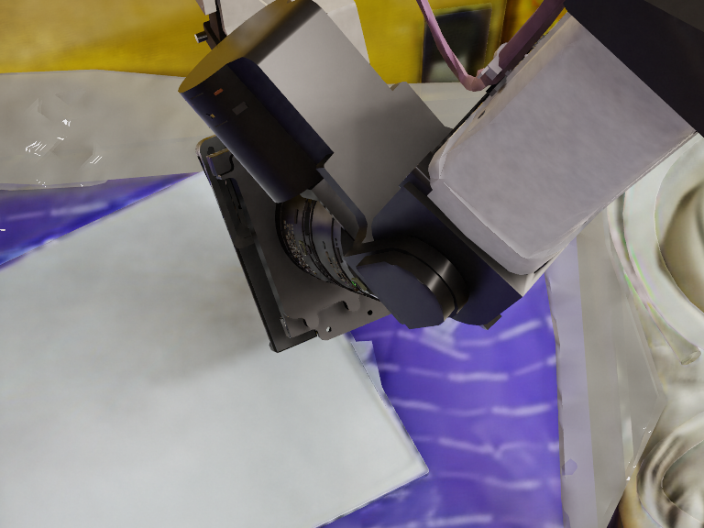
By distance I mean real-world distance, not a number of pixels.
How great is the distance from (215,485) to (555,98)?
388mm

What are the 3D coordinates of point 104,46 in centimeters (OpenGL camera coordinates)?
(-12.9, 11.3, -113.3)

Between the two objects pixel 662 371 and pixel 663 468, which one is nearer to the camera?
pixel 663 468

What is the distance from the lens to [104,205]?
1.109m

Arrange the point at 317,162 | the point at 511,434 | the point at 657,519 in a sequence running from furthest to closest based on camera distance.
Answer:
1. the point at 511,434
2. the point at 657,519
3. the point at 317,162

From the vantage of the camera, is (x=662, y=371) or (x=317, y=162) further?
(x=662, y=371)

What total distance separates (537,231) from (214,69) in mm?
162

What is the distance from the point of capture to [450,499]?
1.004m

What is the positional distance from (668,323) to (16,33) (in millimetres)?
365

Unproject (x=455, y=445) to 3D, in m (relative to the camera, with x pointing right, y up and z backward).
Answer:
(0.048, -0.085, -1.020)

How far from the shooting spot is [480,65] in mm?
1195

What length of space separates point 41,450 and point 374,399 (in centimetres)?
15.8

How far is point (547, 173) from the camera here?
709mm

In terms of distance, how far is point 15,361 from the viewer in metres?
1.047

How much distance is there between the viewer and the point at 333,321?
95.7 centimetres

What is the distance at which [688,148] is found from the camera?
3.482 feet

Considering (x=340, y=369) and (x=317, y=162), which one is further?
(x=340, y=369)

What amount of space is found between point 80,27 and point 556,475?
0.337m

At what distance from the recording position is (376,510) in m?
1.002

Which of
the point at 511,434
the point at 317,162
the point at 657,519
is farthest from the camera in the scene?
the point at 511,434

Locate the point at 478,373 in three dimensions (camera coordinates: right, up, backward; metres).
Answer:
(0.060, -0.052, -1.042)

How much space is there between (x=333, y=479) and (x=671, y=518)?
158 mm

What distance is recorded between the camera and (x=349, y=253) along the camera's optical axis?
2.677 ft
